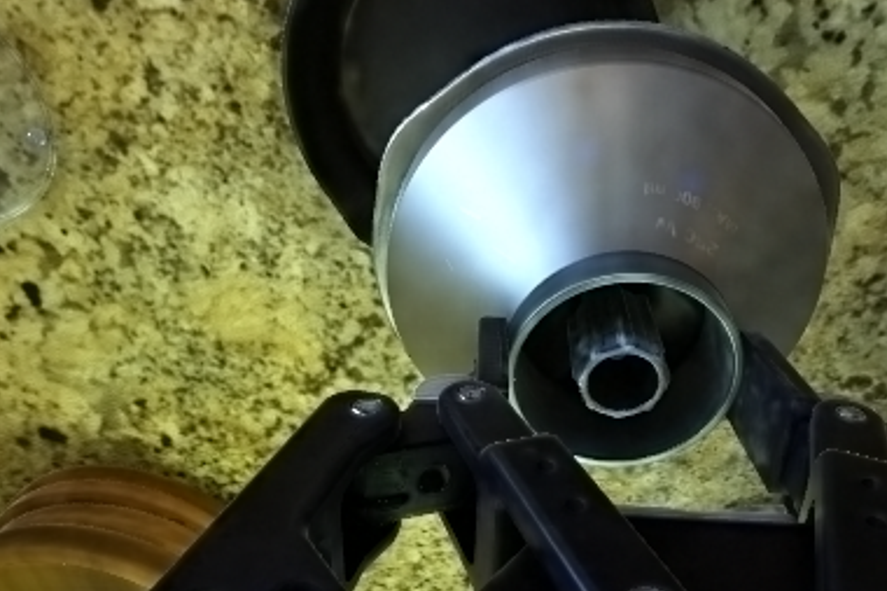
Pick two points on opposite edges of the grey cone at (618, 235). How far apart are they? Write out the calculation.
Physical span ≈ 12.6 cm
Edge pixels: (404, 120), (802, 334)
Span in the image = √((802 - 404)² + (334 - 120)²) = 452 px
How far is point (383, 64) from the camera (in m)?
0.301
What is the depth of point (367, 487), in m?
0.117
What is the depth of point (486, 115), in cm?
16.9
